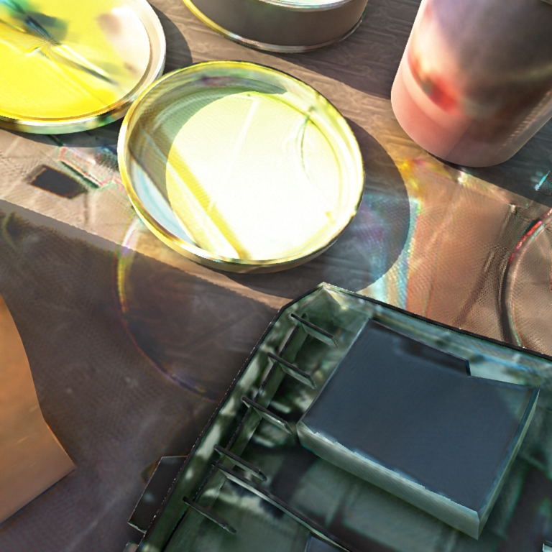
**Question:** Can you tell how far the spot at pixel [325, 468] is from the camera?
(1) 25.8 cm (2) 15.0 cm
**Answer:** 1

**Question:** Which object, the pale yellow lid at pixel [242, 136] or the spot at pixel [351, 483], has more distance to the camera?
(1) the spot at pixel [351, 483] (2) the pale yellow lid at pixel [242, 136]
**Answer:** 2

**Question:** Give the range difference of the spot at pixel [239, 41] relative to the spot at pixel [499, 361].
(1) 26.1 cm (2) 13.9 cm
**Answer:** 2

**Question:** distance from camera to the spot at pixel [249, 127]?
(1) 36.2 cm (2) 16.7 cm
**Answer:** 1

